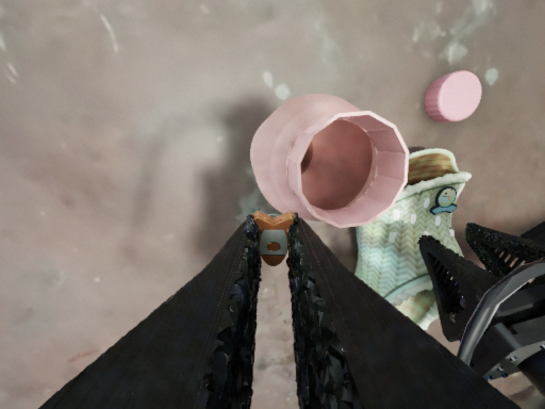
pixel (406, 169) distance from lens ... 0.10 m
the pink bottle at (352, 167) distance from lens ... 0.18 m
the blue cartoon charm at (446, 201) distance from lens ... 0.26 m
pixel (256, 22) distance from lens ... 0.26 m
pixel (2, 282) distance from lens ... 0.30 m
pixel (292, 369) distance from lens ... 0.38 m
